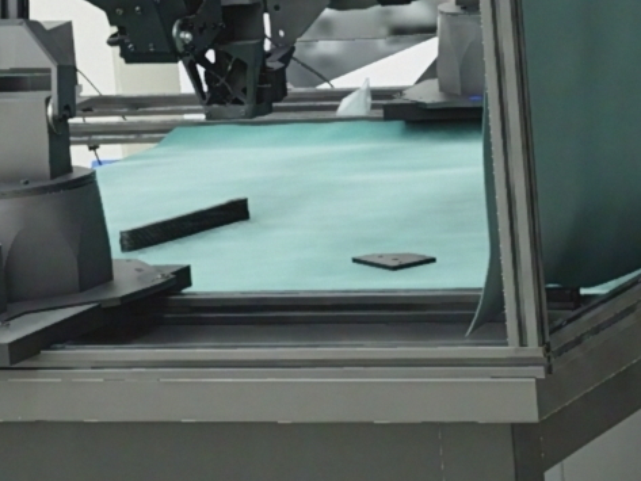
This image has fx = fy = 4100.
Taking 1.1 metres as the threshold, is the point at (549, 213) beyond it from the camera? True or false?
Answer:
True
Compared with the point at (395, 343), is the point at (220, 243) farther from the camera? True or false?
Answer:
True
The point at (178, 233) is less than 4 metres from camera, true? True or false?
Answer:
True
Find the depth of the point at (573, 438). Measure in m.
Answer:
2.7
